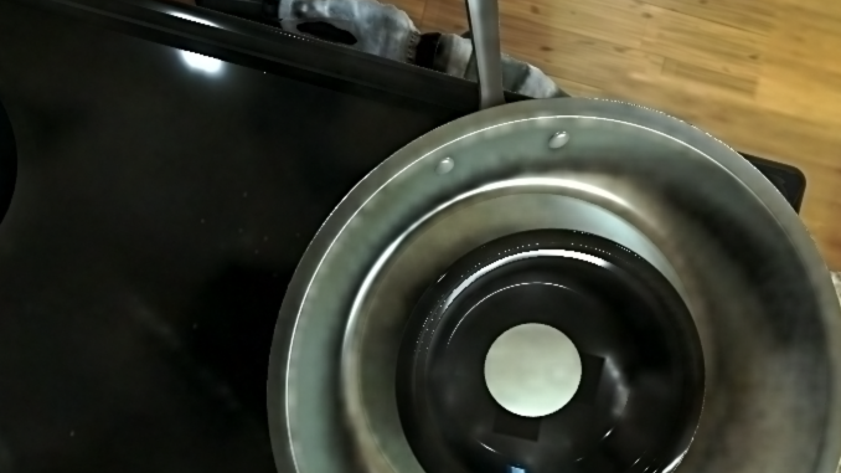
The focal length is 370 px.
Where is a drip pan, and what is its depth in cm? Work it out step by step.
Location: (630, 432)
Edge pixels: (394, 380), (705, 380)
Span in the image = 705 − 394 = 311 px
True span ≈ 18.4 cm
Depth = focal length × true span ÷ span in the image = 370 × 18.4 ÷ 311 = 21.9 cm
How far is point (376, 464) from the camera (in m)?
0.24
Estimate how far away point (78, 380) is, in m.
0.25
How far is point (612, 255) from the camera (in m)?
0.21
